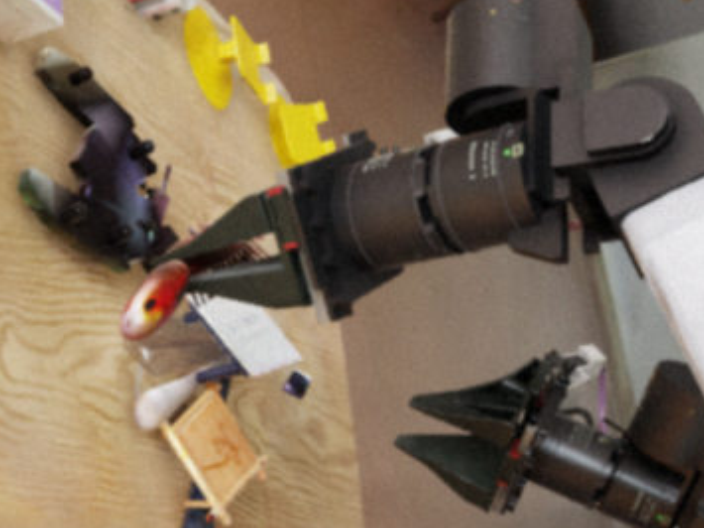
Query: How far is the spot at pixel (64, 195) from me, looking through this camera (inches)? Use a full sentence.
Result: The estimated depth of the spot at pixel (64, 195) from the camera is 35.5 inches.
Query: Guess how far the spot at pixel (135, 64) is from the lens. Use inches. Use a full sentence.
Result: The estimated depth of the spot at pixel (135, 64) from the camera is 43.0 inches.
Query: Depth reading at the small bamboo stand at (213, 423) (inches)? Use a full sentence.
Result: The distance from the camera to the small bamboo stand at (213, 423) is 39.6 inches.
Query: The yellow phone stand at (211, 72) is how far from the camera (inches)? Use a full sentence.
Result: From the viewpoint of this photo, the yellow phone stand at (211, 72) is 48.2 inches away.
